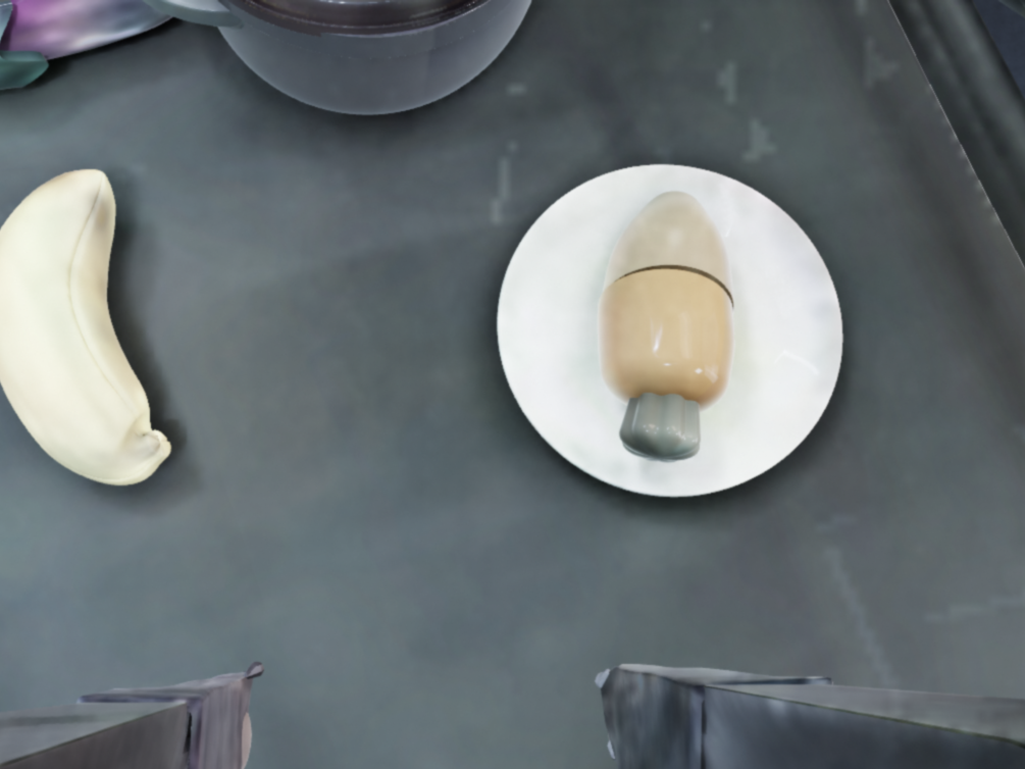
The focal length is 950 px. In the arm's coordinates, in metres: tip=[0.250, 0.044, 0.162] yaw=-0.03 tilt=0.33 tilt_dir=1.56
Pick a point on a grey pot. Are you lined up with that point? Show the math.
Grey pot: pixel (379, 83)
Going straight down, the gripper lands at: (401, 628)
Offset right in the image ≈ -0.007 m
Offset up in the image ≈ 0.154 m
Image right, in the arm's axes = (cos(yaw), sin(yaw)) = (cos(-0.03), sin(-0.03)) = (1.000, -0.030)
Image up, in the arm's axes = (-sin(yaw), cos(yaw)) = (0.030, 1.000)
Move = offset right × image right + offset up × image up = -0.007 × (1.000, -0.030) + 0.154 × (0.030, 1.000) = (-0.002, 0.154) m
New position = tip + move = (0.250, 0.044) + (-0.002, 0.154) = (0.248, 0.198) m
Distance to move = √((-0.002)² + 0.154²) = 0.154 m
Lined up (within 0.02 m)? 0.154 ≥ 0.02, so no
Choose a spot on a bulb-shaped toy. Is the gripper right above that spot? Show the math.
Bulb-shaped toy: pixel (641, 335)
Going straight down, the gripper lands at: (401, 628)
Offset right in the image ≈ 0.062 m
Offset up in the image ≈ 0.077 m
Image right, in the arm's axes = (cos(yaw), sin(yaw)) = (cos(-0.03), sin(-0.03)) = (1.000, -0.030)
Image up, in the arm's axes = (-sin(yaw), cos(yaw)) = (0.030, 1.000)
Move = offset right × image right + offset up × image up = 0.062 × (1.000, -0.030) + 0.077 × (0.030, 1.000) = (0.064, 0.075) m
New position = tip + move = (0.250, 0.044) + (0.064, 0.075) = (0.314, 0.119) m
Distance to move = √(0.064² + 0.075²) = 0.099 m
Lined up (within 0.02 m)? 0.099 ≥ 0.02, so no
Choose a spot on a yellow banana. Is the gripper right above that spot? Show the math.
Yellow banana: pixel (63, 376)
Going straight down, the gripper lands at: (401, 628)
Offset right in the image ≈ -0.091 m
Offset up in the image ≈ 0.067 m
Image right, in the arm's axes = (cos(yaw), sin(yaw)) = (cos(-0.03), sin(-0.03)) = (1.000, -0.030)
Image up, in the arm's axes = (-sin(yaw), cos(yaw)) = (0.030, 1.000)
Move = offset right × image right + offset up × image up = -0.091 × (1.000, -0.030) + 0.067 × (0.030, 1.000) = (-0.089, 0.070) m
New position = tip + move = (0.250, 0.044) + (-0.089, 0.070) = (0.161, 0.114) m
Distance to move = √((-0.089)² + 0.070²) = 0.113 m
Lined up (within 0.02 m)? 0.113 ≥ 0.02, so no
